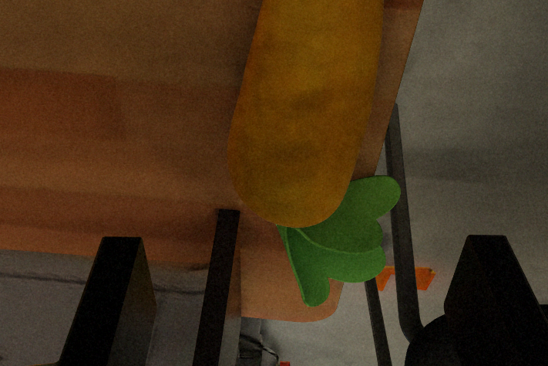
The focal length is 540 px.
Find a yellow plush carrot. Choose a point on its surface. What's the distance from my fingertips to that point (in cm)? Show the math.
Where the fingertips would meet: pixel (301, 246), depth ≈ 10.9 cm
Yellow plush carrot: pixel (300, 53), depth ≈ 12.3 cm
Forward = object depth - fingertip depth = 12.3 - 10.9 = 1.4 cm
Right of the fingertips ≈ 0.1 cm
Down from the fingertips ≈ -4.3 cm
Distance = sqrt(forward^2 + right^2 + down^2) = sqrt(1.4^2 + 0.1^2 + (-4.3)^2) = 4.5 cm
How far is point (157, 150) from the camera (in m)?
0.19
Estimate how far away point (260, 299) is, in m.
0.28
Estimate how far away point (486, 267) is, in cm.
9.2
